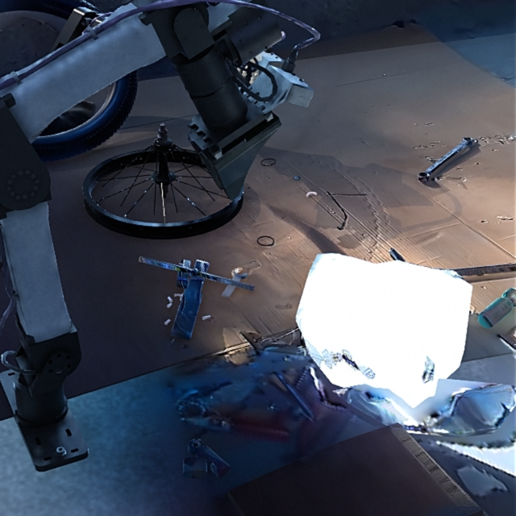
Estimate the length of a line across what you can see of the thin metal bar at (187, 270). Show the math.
True size ≈ 19.2 cm
Opposite edges: (138, 259), (254, 286)
Size in the image = √((254 − 138)² + (286 − 259)²) = 119 px
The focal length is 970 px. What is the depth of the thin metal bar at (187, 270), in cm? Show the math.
Depth = focal length × true size ÷ size in the image = 970 × 19.2 ÷ 119 = 156.5 cm
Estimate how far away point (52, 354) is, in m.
1.204
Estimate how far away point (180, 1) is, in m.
1.034
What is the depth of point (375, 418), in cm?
131.0
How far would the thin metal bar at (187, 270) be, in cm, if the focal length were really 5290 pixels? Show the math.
Depth = focal length × true size ÷ size in the image = 5290 × 19.2 ÷ 119 = 853.5 cm
